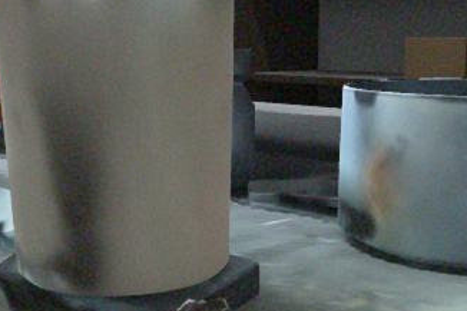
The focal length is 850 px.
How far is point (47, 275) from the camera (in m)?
0.30
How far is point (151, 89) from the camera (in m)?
0.28
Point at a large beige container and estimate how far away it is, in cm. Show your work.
Position in the image: (122, 195)
Edge pixels: (4, 131), (231, 131)
Apparent span = 231 - 4 = 227 px
True span ≈ 8.0 cm
Distance = focal length × true span / apparent span = 850 × 8.0 / 227 = 30.0 cm
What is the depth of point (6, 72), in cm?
29.4
